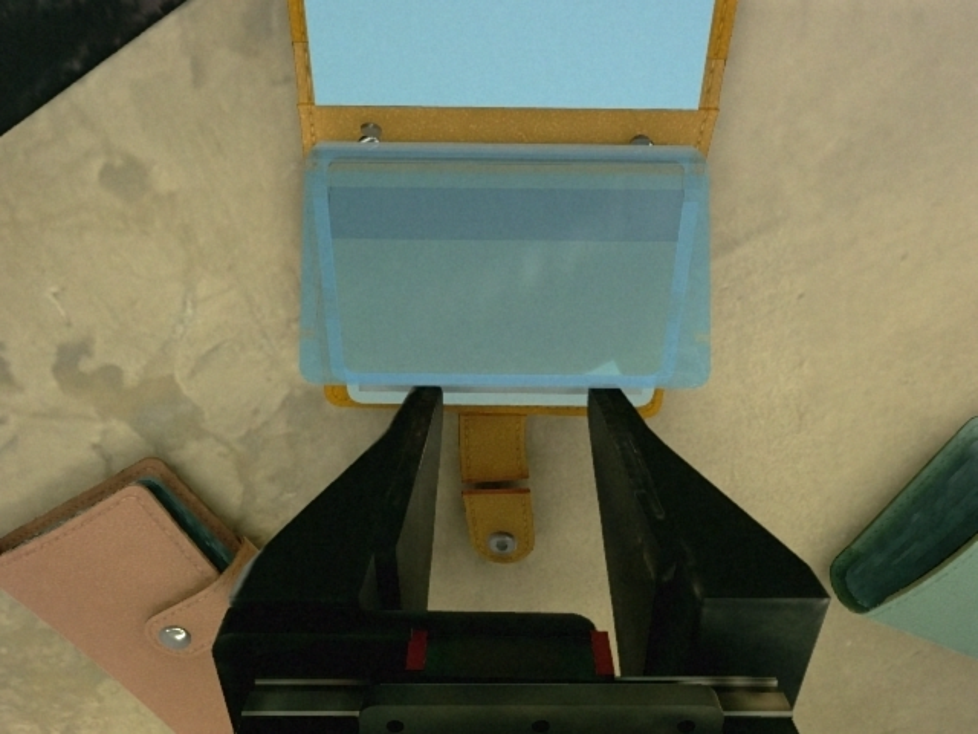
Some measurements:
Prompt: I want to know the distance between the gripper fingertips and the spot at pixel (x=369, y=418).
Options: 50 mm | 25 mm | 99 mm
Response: 50 mm

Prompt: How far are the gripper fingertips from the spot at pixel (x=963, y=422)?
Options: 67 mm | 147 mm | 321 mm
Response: 147 mm

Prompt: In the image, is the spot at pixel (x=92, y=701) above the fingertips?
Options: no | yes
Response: no

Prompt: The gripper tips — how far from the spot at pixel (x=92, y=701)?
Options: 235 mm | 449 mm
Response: 235 mm

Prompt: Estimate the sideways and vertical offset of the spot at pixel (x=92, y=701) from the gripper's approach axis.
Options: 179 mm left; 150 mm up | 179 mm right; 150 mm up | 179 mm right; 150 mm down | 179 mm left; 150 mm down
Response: 179 mm left; 150 mm down

